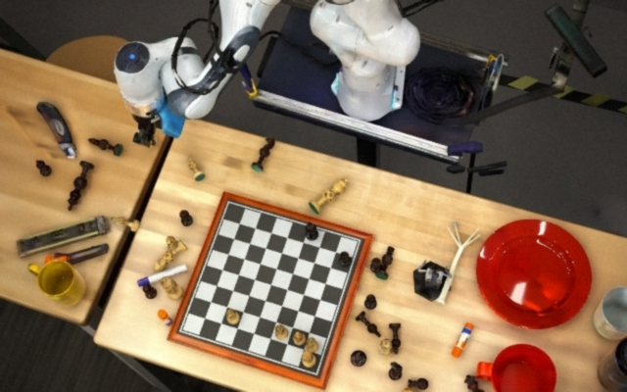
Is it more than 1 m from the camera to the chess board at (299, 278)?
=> yes
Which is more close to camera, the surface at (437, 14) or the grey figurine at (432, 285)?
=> grey figurine at (432, 285)
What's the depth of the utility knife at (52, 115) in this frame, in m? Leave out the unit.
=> 2.41
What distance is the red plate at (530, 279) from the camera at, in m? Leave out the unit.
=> 2.22
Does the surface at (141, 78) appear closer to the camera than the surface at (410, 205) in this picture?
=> yes
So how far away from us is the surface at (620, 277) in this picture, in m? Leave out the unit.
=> 2.21
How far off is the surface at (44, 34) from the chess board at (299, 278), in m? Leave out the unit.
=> 1.90
